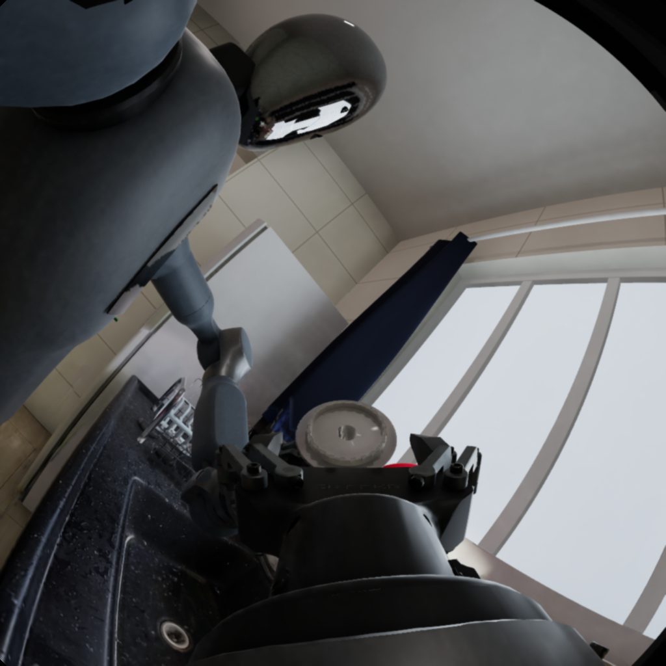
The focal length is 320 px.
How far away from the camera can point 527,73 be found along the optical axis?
0.805m

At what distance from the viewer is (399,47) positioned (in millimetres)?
1072

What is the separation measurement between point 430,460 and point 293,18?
0.446m

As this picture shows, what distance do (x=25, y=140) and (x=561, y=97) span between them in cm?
149.8

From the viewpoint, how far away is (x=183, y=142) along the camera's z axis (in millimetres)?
165

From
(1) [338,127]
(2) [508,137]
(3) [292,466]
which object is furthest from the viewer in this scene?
(2) [508,137]

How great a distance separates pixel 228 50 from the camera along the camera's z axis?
0.222m

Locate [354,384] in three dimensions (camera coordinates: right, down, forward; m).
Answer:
(0.071, 0.173, 1.064)

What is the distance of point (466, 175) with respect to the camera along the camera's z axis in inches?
57.00

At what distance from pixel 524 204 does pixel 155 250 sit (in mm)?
1641

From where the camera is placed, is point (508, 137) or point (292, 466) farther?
point (508, 137)

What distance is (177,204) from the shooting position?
20.5 cm

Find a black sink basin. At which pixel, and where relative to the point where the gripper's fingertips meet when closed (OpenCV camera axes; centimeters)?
(250,578), offset (-19.4, 47.3, 32.9)

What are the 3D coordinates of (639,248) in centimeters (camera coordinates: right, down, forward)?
(94.2, -26.1, 64.5)

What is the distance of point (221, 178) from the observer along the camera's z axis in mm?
254

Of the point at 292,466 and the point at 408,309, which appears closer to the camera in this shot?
the point at 292,466

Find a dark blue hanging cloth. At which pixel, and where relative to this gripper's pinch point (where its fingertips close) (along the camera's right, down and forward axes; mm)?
(384, 337), offset (173, -59, 895)

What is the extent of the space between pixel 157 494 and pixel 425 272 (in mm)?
1143

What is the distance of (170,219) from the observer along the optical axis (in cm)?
21.2
